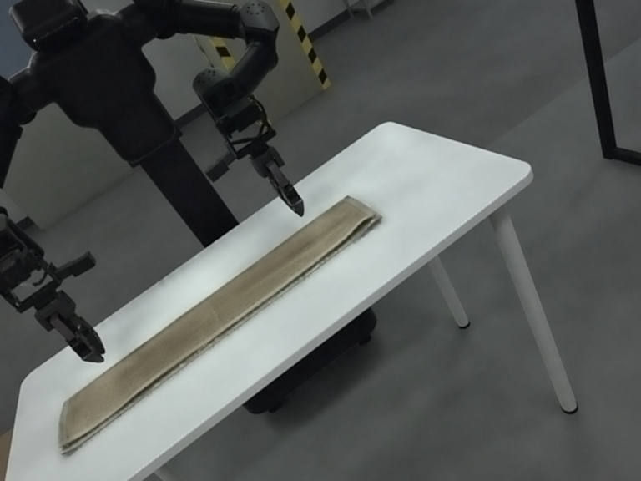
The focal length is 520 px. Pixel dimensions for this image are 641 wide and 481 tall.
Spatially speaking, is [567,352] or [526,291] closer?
[526,291]

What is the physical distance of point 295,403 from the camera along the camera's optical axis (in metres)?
1.909

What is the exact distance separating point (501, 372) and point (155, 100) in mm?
1307

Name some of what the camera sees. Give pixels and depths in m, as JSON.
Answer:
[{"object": "tan towel", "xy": [223, 304], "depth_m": 1.136}]

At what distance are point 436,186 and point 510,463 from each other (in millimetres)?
814

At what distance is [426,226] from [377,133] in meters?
0.516

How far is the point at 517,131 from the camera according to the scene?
258.4cm

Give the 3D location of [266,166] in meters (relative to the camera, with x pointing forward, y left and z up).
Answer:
(1.131, 0.117, 0.160)

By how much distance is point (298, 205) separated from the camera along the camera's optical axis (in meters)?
1.156

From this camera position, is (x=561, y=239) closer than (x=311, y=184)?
No

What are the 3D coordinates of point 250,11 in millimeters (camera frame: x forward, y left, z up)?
(1249, 167, 549)

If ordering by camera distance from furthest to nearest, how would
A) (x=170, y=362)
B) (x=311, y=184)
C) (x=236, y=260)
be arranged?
(x=311, y=184) → (x=236, y=260) → (x=170, y=362)

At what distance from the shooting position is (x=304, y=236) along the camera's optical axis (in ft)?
3.915

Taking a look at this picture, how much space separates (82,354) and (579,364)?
133.2cm

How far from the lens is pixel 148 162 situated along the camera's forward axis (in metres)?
1.663

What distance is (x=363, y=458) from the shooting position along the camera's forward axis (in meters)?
1.614

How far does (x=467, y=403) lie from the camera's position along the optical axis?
159.0 cm

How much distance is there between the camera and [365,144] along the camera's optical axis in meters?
1.431
